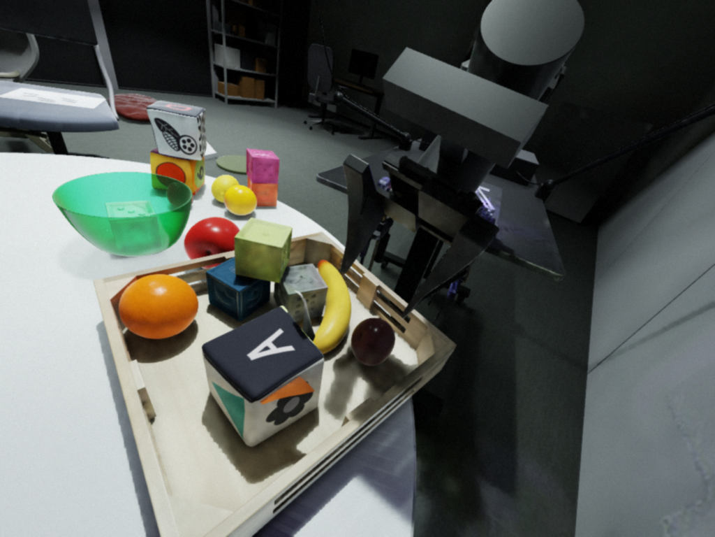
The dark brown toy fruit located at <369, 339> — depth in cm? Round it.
32 centimeters

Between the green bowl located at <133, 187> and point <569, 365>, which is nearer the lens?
the green bowl located at <133, 187>

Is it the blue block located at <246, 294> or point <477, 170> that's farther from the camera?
the blue block located at <246, 294>

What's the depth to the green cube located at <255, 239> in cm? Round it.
33 centimeters

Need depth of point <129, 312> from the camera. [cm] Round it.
27 centimeters

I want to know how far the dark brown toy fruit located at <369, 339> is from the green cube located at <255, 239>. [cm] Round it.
17 centimeters

